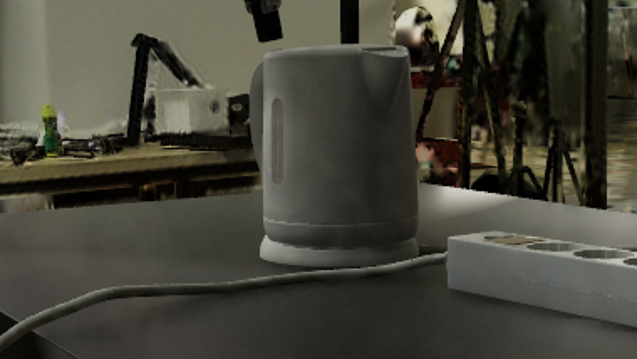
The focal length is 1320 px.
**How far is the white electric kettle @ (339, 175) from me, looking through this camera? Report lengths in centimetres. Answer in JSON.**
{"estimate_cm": 107}

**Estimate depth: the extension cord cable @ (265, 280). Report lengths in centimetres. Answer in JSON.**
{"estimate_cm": 99}

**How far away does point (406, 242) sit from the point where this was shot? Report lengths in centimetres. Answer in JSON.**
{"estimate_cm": 111}

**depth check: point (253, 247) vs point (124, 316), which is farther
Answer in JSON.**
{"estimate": "point (253, 247)"}

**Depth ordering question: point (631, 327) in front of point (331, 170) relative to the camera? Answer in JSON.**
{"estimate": true}

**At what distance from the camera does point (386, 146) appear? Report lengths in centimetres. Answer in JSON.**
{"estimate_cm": 108}

